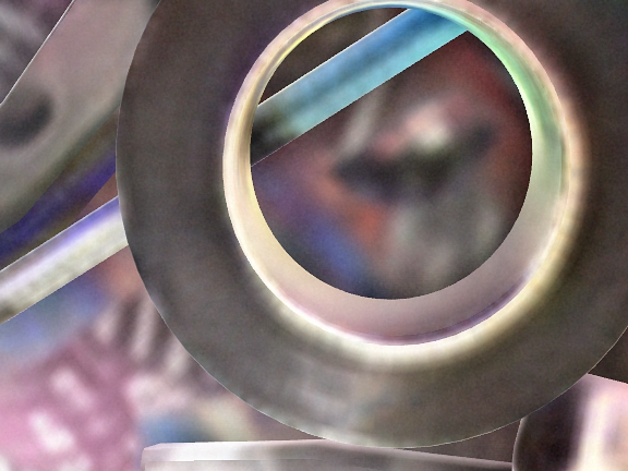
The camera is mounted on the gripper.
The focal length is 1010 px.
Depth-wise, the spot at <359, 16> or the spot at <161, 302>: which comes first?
The spot at <161, 302>.
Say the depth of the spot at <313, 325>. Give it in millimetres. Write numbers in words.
One hundred thirteen millimetres.
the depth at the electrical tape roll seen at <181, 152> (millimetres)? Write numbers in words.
One hundred nine millimetres.
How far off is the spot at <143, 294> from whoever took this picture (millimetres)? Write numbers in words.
One hundred forty-six millimetres.
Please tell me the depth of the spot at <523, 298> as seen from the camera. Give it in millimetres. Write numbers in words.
One hundred eleven millimetres.
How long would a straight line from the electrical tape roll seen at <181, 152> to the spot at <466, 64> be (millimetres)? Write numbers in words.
Forty-seven millimetres.
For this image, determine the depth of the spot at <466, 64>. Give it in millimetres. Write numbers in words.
One hundred thirty-seven millimetres.
